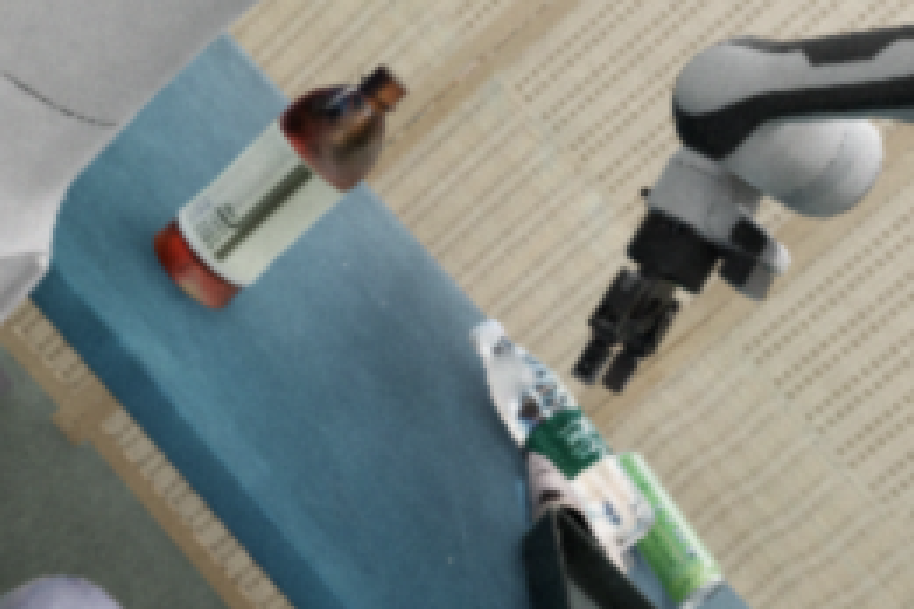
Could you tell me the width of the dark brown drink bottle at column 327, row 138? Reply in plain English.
The estimated width of the dark brown drink bottle at column 327, row 138 is 2.5 inches.
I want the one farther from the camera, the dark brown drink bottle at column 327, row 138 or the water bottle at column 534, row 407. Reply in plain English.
Depth comparison of the dark brown drink bottle at column 327, row 138 and the water bottle at column 534, row 407: the farther is the water bottle.
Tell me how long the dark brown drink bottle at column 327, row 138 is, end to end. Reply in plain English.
The physical length of the dark brown drink bottle at column 327, row 138 comes to roughly 7.5 inches.
